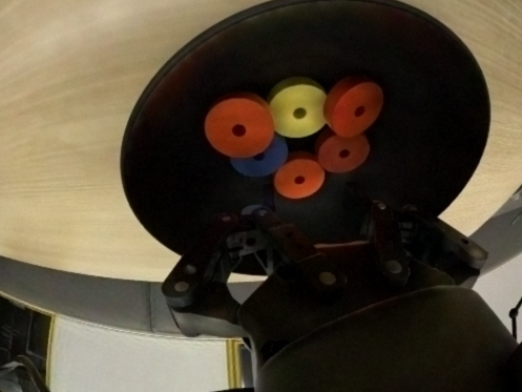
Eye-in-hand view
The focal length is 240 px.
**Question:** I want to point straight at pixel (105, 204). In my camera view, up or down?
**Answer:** down

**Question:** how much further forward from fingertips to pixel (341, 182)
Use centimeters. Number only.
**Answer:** 0.8

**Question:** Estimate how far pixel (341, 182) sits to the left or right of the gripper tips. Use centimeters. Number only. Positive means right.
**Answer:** 2.8

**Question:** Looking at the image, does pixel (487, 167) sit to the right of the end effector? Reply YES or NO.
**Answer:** YES

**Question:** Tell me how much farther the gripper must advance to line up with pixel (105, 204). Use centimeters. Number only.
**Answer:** 2.1

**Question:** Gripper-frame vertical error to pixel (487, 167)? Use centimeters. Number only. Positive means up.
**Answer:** 1.0

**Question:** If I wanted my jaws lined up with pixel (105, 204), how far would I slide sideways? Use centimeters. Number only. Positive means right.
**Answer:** -18.5

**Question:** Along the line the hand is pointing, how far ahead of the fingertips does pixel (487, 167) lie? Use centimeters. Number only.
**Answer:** 3.2

